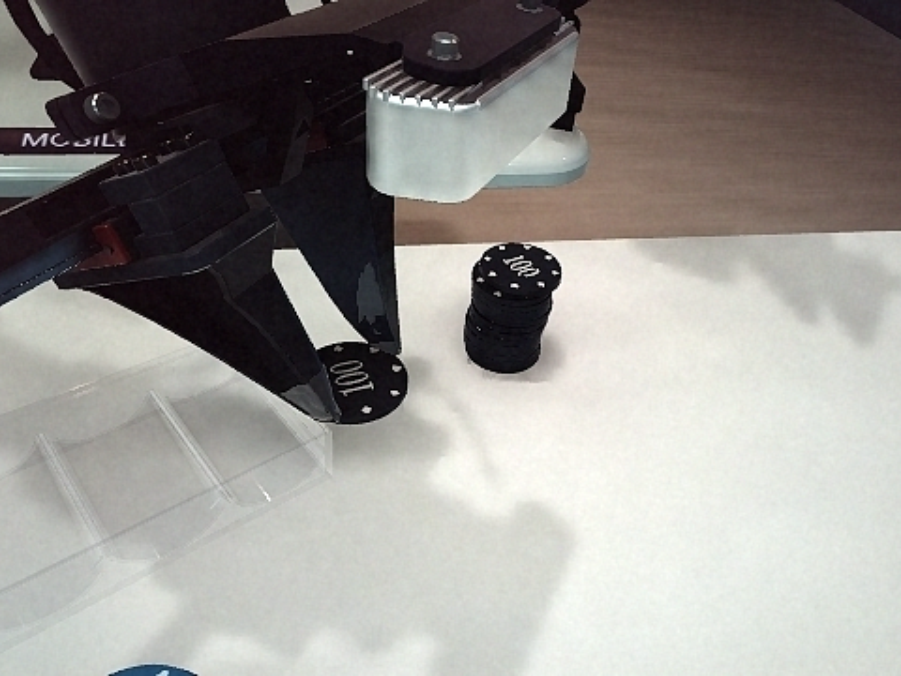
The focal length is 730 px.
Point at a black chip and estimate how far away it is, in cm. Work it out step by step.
Pixel: (511, 263)
Opposite edges: (481, 268), (560, 268)
Size in pixels = 560 - 481 = 79 px
Actual size: about 3.8 cm
Distance from the camera = focal length * actual size / size in pixels = 730 * 3.8 / 79 = 35.1 cm
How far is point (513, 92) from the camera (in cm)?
16.0
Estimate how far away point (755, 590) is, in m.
0.29
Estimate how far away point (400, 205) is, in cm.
187.1
